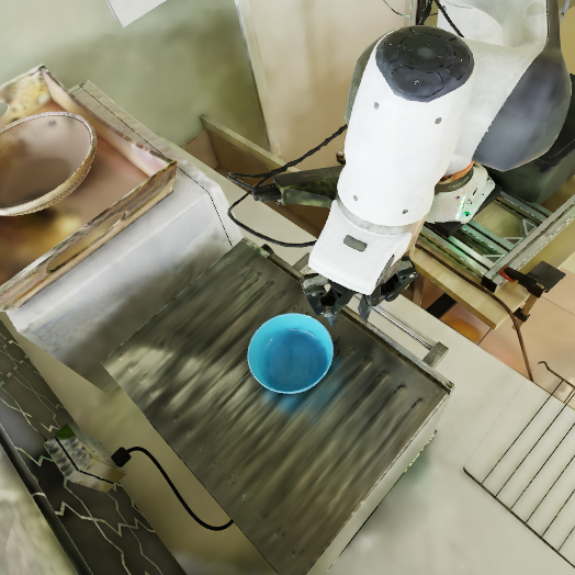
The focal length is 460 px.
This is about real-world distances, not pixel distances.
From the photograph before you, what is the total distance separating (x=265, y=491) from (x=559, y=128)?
19.59 inches

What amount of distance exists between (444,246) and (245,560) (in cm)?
82.7

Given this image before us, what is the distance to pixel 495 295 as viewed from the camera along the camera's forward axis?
1.106 meters

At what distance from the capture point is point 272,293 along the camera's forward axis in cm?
71.8

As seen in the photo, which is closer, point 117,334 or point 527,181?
point 117,334

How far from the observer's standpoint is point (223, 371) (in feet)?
2.163

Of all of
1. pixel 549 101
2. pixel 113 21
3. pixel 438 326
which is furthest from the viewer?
pixel 113 21

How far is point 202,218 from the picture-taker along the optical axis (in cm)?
81.4

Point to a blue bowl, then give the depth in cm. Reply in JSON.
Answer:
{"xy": [297, 351], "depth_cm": 65.5}

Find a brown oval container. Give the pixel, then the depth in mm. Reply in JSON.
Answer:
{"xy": [60, 141], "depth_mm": 874}

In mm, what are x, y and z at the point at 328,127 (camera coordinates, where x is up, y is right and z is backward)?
(711, 183, -2033)

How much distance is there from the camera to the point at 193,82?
54.85 inches

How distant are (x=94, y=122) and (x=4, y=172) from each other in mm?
190

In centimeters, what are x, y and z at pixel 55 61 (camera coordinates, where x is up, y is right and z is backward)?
(53.7, -55.3, -109.1)

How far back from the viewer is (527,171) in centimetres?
111.5

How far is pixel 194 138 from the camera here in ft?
4.811

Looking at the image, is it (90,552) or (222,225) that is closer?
(90,552)

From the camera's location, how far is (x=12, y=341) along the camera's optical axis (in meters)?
1.019

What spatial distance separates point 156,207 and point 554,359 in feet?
5.438
